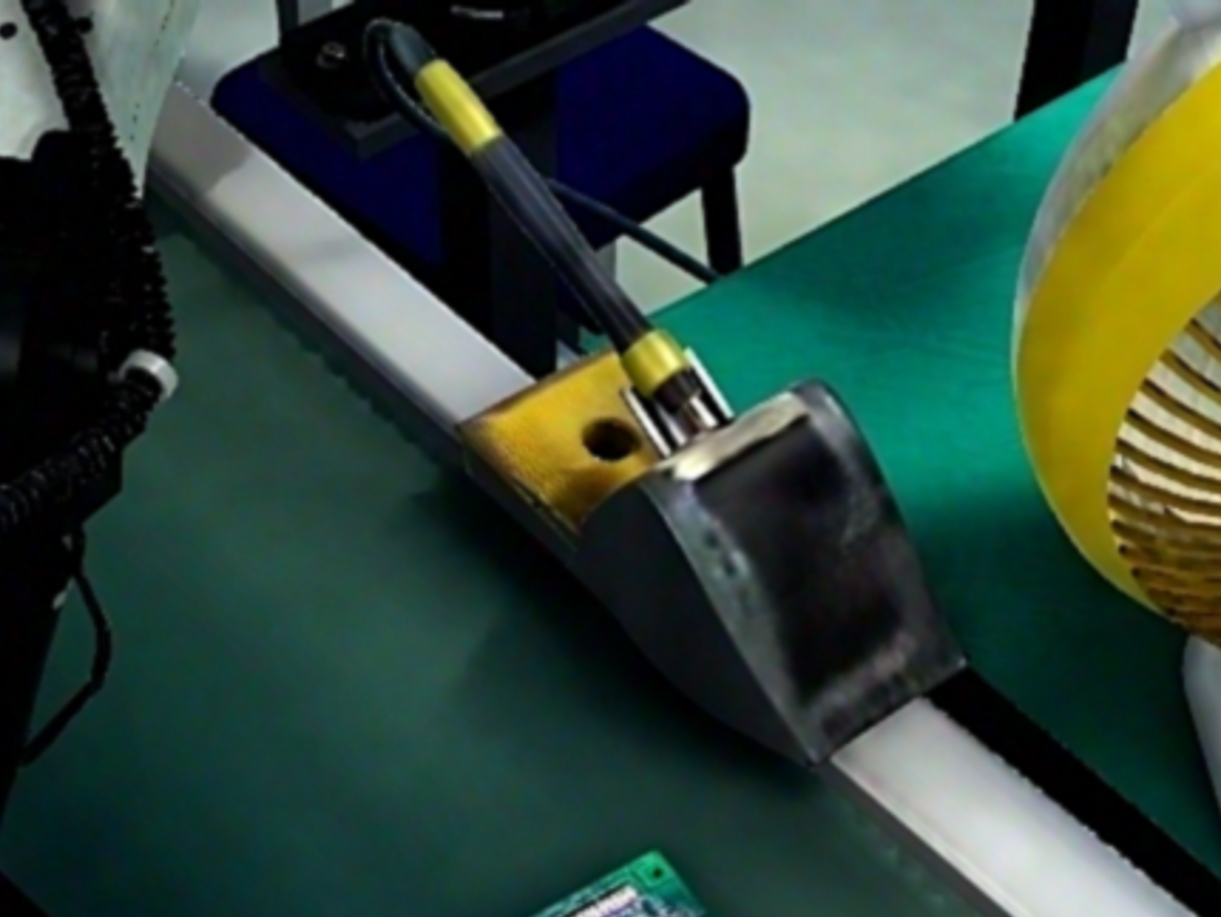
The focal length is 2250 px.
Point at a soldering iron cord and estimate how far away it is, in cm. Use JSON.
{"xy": [580, 202], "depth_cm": 93.5}
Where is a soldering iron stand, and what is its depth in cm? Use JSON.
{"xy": [748, 523], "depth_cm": 72.0}
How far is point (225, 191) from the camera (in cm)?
94.5
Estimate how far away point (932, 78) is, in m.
2.231
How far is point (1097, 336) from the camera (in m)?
0.614
